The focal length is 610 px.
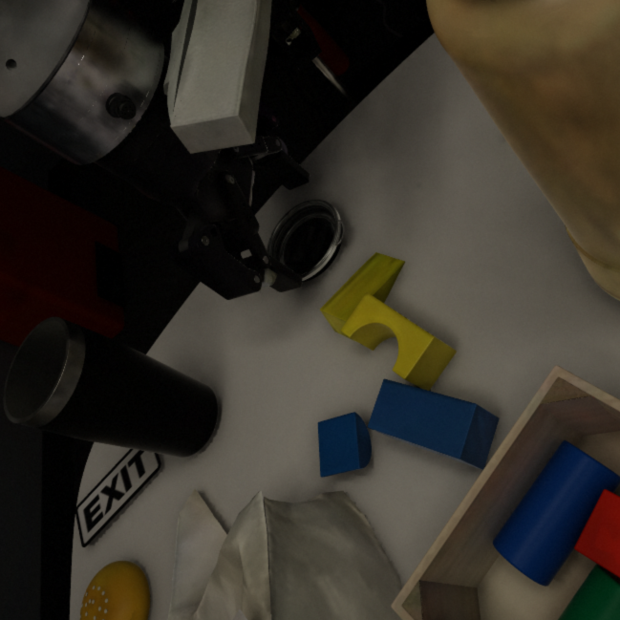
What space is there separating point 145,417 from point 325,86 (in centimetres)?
156.1

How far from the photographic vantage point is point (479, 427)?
12.74 inches

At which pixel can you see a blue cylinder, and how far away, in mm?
[555,502], 277 mm

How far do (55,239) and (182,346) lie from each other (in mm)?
1590

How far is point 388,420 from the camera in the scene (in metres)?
0.346

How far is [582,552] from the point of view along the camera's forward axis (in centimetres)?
26.3

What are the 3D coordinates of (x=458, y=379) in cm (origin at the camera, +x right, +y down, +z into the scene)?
(8.7, 4.1, 36.4)

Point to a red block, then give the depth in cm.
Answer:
(618, 524), 25.9 cm

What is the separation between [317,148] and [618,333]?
0.297 m

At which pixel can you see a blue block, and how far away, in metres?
[421,407], 0.337 metres

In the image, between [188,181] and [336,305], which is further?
[336,305]

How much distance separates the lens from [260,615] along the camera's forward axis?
302 mm

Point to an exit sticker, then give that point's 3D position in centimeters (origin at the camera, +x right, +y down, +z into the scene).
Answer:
(125, 488), at (-15.1, 14.6, 50.4)

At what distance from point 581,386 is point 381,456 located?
0.148 meters

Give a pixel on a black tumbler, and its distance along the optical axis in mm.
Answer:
[65, 379], 369 mm

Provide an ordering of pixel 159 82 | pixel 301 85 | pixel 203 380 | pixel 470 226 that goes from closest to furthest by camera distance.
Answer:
pixel 159 82, pixel 470 226, pixel 203 380, pixel 301 85

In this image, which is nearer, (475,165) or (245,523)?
(245,523)

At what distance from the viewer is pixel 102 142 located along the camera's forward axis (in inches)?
12.60

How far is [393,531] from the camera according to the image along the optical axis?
13.93 inches

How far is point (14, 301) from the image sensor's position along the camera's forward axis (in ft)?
5.771

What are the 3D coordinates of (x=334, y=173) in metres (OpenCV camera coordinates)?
(0.020, -0.111, 0.499)

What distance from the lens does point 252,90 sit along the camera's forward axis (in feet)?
0.956

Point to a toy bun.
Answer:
(124, 588)
